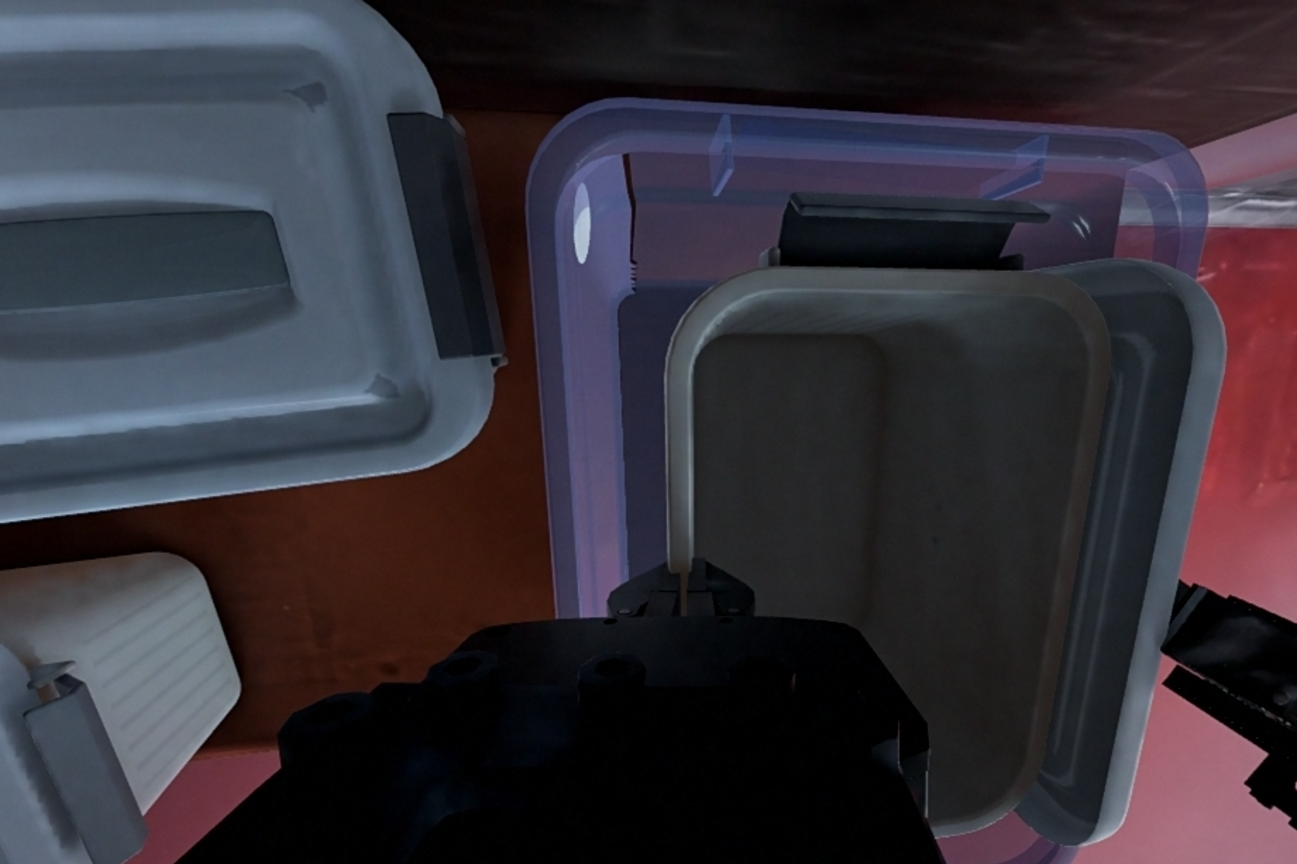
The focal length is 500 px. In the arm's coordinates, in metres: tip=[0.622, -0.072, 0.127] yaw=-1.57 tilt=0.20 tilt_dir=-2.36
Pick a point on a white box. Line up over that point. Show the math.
White box: pixel (140, 695)
Going straight down, the gripper lands at: (662, 478)
Gap right in the image ≈ -0.284 m
Gap up in the image ≈ -0.090 m
Image right, in the arm's axes = (cos(yaw), sin(yaw)) = (cos(-1.57), sin(-1.57)) = (0.001, -1.000)
Image up, in the arm's axes = (-sin(yaw), cos(yaw)) = (1.000, 0.001)
Move = gap right × image right + gap up × image up = -0.284 × (0.001, -1.000) + (-0.090) × (1.000, 0.001) = (-0.090, 0.284) m
Goal = tip + move = (0.622, -0.072) + (-0.090, 0.284) = (0.532, 0.212) m
Distance to move = √((-0.090)² + 0.284²) = 0.298 m
Already lined up (within 0.02 m)? 0.298 ≥ 0.02, so no
